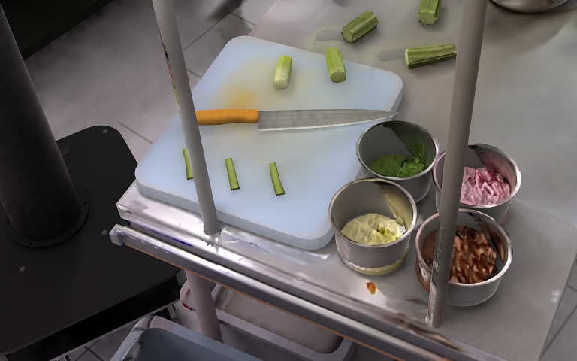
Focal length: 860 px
For this image, determine the depth of the knife near [273, 122]. Report lengths in m. Answer: Approx. 1.46 meters
So is the green gourd segment near [445, 53] further from the camera than 3 meters, would you say? Answer: No
which one is more distant point [44, 75] or point [222, 273] Answer: Point [44, 75]
Does point [445, 252] or the steel container near [391, 141] sit farther from the camera? Answer: The steel container near [391, 141]
I wonder if point [460, 295] is further away from the camera than point [167, 277]. Answer: No
